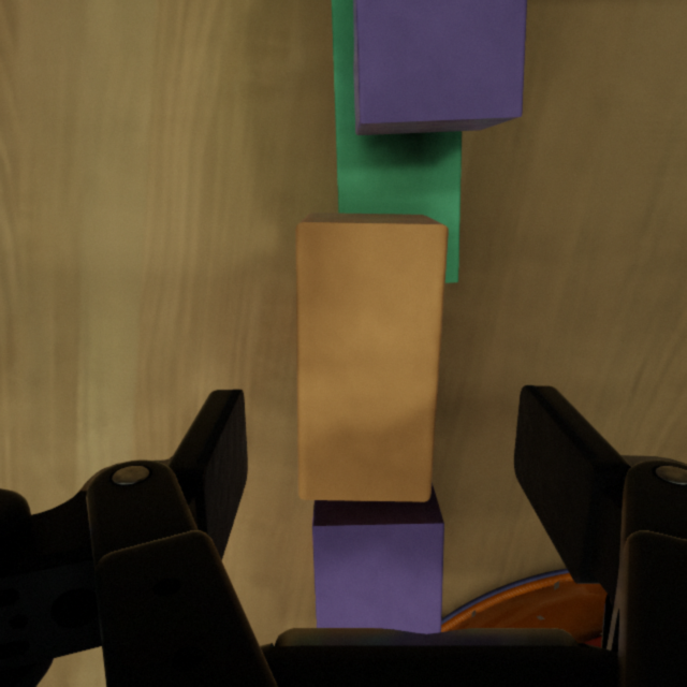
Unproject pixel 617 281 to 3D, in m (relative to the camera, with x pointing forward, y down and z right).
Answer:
(0.252, -0.027, 0.121)

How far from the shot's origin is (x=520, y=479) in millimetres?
124

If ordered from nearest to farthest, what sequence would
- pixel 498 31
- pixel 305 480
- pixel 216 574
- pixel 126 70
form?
pixel 216 574, pixel 498 31, pixel 305 480, pixel 126 70

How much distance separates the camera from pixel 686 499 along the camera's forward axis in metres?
0.074

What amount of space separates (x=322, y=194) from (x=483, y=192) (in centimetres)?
6.8

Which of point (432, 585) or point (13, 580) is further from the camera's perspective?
point (432, 585)

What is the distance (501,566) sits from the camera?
293 mm

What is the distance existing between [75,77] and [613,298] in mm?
244

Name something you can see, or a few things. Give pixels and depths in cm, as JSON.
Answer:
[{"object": "small wooden arch block", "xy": [346, 321], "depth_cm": 14.2}]

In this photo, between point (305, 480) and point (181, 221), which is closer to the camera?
point (305, 480)

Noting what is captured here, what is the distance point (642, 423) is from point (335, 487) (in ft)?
0.608

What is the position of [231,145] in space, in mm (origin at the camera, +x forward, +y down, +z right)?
(236, -82, -46)

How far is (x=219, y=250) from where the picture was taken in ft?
0.813

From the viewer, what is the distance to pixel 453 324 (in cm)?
25.7

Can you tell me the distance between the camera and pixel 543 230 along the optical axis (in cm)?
24.6

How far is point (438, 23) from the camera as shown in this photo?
0.123 m

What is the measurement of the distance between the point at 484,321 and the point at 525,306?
1.9 centimetres

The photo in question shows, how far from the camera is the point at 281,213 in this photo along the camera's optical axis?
0.243m
